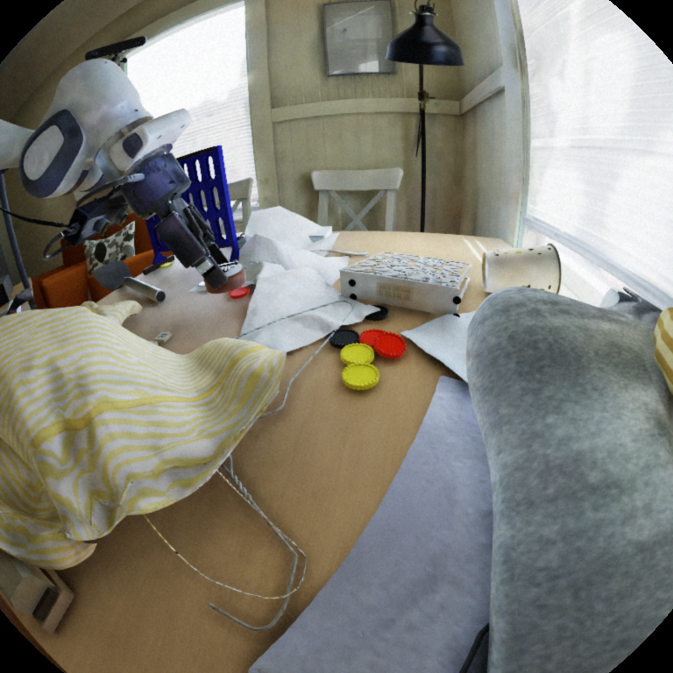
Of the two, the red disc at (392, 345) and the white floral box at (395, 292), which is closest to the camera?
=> Closer: the red disc
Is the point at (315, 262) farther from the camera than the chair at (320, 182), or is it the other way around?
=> The chair at (320, 182), it's more distant.
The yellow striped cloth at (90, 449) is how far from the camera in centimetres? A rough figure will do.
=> Somewhere near 11cm.
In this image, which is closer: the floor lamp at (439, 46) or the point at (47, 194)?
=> That would be the point at (47, 194).
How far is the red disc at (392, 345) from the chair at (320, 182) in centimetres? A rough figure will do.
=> Looks like 118cm.
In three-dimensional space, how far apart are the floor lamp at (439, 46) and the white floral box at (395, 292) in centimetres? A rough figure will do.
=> It's about 63cm.
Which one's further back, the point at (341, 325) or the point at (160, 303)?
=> The point at (160, 303).
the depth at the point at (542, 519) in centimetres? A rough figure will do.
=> The point at (542, 519) sits about 8cm away.
